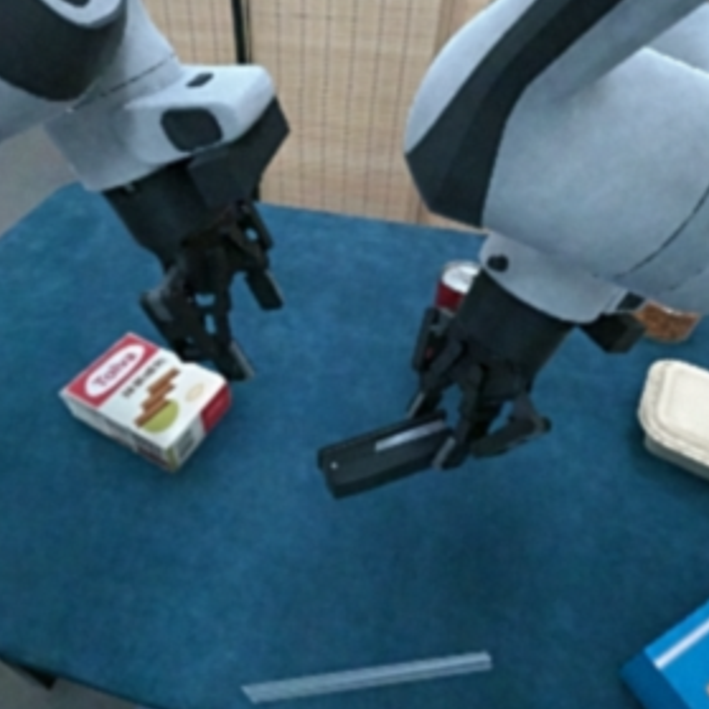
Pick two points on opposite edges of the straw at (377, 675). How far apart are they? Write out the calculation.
Actual size ≈ 18.8 cm
Opposite edges: (249, 694), (490, 660)
Apparent size = sqrt((490 - 249)^2 + (694 - 660)^2) = 243 px
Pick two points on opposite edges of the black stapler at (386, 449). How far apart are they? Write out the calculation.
Actual size ≈ 4.1 cm
Opposite edges: (379, 429), (396, 479)
Apparent size = sqrt((396 - 379)^2 + (479 - 429)^2) = 53 px
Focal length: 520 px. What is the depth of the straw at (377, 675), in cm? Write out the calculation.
Depth = focal length * actual size / apparent size = 520 * 18.8 / 243 = 40.2 cm
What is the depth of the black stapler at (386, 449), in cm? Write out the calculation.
Depth = focal length * actual size / apparent size = 520 * 4.1 / 53 = 40.2 cm
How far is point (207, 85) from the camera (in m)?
0.283
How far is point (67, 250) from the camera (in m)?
0.841
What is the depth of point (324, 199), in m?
1.600
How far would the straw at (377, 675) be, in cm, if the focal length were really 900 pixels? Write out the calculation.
Depth = focal length * actual size / apparent size = 900 * 18.8 / 243 = 69.6 cm
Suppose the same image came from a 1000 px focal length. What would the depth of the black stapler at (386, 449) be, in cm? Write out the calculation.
Depth = focal length * actual size / apparent size = 1000 * 4.1 / 53 = 77.4 cm
